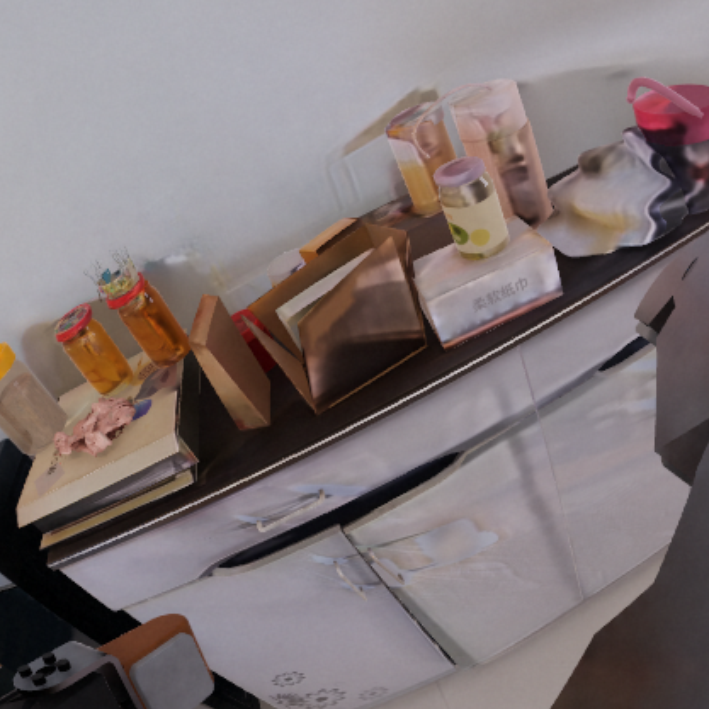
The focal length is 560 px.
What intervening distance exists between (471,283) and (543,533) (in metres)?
0.542

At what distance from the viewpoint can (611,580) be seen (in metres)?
1.162

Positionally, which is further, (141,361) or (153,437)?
(141,361)

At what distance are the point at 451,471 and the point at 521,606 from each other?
0.513 m

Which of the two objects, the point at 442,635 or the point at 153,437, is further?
the point at 442,635

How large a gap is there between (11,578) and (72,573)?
0.525 ft

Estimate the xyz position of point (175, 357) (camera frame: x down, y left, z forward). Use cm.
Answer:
(0.9, 27.5, 82.7)

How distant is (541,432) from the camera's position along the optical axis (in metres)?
0.799

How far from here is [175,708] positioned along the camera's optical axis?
0.131 meters

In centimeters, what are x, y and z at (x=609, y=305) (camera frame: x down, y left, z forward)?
(-6.3, -35.3, 71.0)

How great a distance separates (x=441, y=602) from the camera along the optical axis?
37.52 inches

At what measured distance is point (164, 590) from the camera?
77.2cm

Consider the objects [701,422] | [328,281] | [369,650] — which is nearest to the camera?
[701,422]

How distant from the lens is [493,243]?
0.669m

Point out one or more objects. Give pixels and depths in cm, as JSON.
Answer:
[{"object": "cardboard box", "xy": [366, 328], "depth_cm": 70.3}, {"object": "white cabinet", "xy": [441, 436], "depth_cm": 74.3}, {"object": "pink cylindrical container", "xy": [504, 119], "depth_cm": 68.6}, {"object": "beige rectangular slab", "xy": [84, 493], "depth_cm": 67.5}, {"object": "plastic bag", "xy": [597, 208], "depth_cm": 69.3}]

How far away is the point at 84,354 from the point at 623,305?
79.8 cm

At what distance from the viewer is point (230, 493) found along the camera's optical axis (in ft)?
2.299

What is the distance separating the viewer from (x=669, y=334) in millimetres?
72
